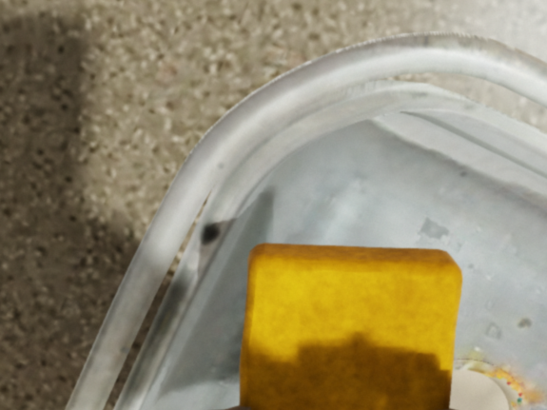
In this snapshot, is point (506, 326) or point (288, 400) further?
point (506, 326)

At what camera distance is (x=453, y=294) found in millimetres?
194

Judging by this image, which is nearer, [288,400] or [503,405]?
[288,400]

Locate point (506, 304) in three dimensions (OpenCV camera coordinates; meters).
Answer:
(0.144, 0.062, 0.420)

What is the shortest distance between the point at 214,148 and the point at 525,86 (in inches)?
4.34

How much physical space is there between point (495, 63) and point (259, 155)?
8.8 cm

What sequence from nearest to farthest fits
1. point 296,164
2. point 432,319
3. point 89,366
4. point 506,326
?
1. point 432,319
2. point 89,366
3. point 296,164
4. point 506,326

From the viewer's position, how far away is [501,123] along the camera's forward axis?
244 mm

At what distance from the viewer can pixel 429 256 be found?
7.93 inches

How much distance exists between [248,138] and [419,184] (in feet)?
0.609

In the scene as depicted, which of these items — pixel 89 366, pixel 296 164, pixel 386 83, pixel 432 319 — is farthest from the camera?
pixel 296 164

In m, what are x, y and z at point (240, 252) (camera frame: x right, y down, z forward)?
(-0.019, 0.027, 0.391)

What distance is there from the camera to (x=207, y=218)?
255 mm

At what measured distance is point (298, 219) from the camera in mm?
408

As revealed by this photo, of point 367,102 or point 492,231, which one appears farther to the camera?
point 492,231

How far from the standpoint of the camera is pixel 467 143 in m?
0.362

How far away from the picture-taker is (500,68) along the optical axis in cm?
23.3

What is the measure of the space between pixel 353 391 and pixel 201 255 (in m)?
0.084

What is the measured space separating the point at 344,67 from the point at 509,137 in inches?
2.84

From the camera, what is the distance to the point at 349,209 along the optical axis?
0.411 m

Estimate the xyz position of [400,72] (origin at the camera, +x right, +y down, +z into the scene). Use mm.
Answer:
(44, -46, 236)

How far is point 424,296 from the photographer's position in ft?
0.640
